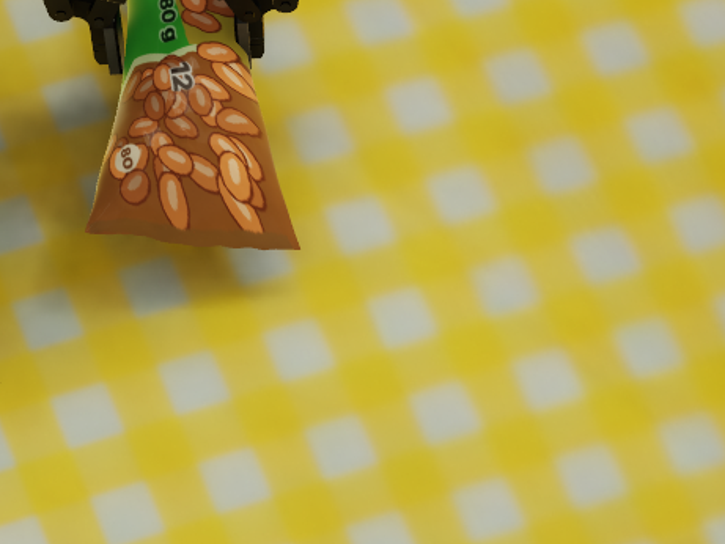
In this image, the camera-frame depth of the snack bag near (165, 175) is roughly 1.8 m.
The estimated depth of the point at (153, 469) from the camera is 1.8 m.
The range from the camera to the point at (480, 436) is 1.9 m.
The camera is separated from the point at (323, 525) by 1.8 m.
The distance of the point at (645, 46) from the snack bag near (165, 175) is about 0.3 m.
